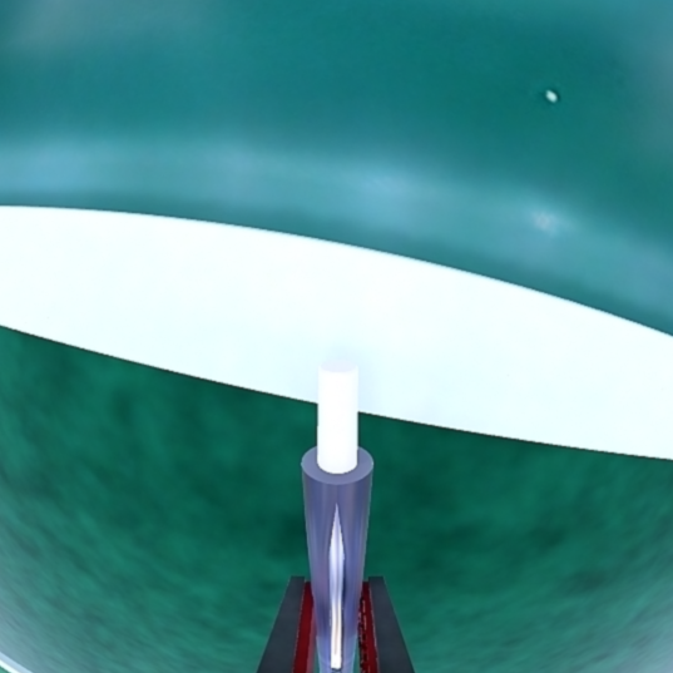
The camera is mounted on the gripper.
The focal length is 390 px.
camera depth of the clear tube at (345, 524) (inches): 3.2
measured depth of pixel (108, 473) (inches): 5.5
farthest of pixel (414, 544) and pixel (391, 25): pixel (414, 544)
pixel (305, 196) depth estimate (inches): 4.1
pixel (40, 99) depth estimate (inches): 3.8
